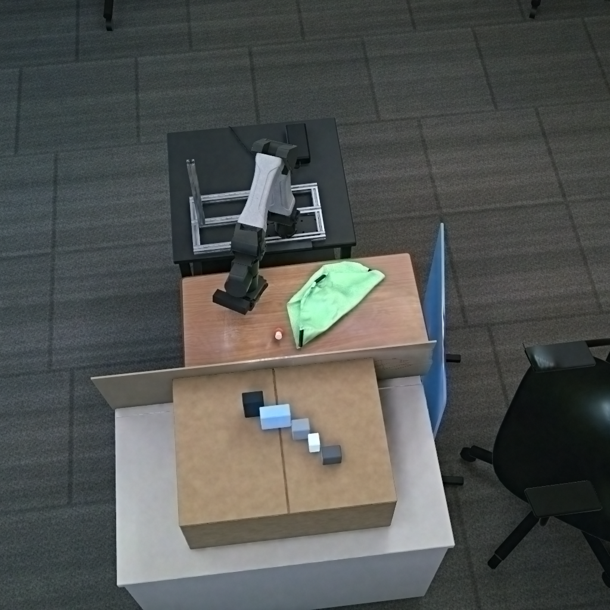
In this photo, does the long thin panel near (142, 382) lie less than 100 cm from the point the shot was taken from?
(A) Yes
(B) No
B
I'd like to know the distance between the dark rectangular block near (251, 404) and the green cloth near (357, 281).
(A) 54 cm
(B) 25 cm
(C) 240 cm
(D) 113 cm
A
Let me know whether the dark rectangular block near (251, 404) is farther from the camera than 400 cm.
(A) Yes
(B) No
B
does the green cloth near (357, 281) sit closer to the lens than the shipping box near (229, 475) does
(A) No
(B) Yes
A
